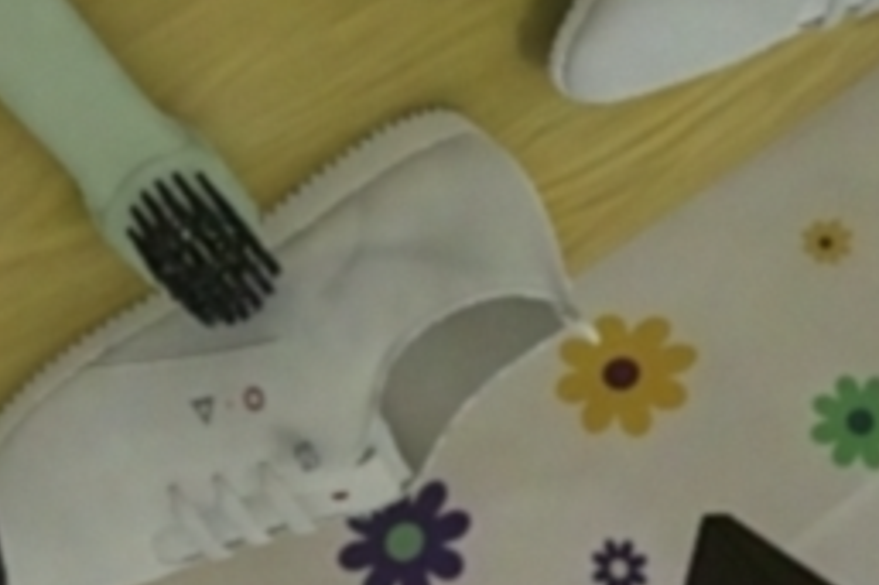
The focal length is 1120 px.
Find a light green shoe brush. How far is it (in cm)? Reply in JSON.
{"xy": [159, 206], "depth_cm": 30.6}
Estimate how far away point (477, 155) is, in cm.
36.5
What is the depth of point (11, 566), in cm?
36.8
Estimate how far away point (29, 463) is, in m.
0.36
